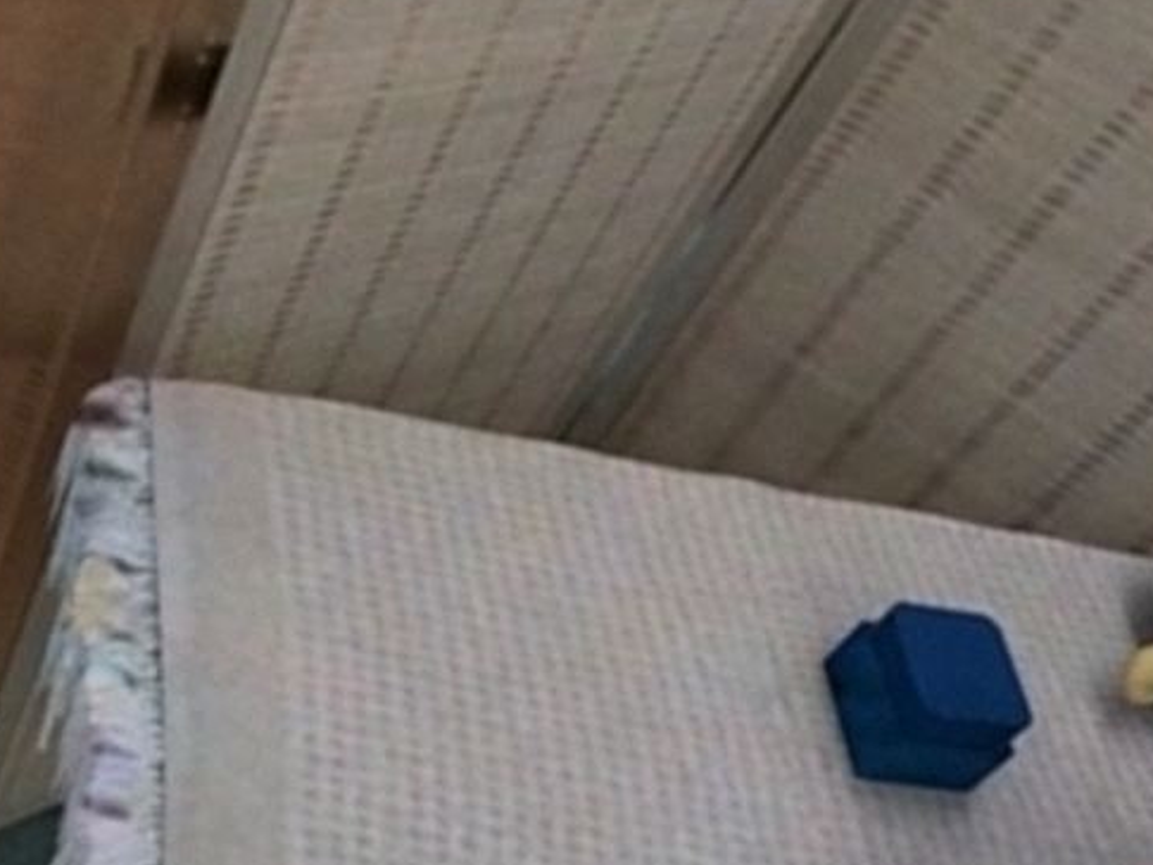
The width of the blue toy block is 8 cm.
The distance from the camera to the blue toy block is 74 cm.
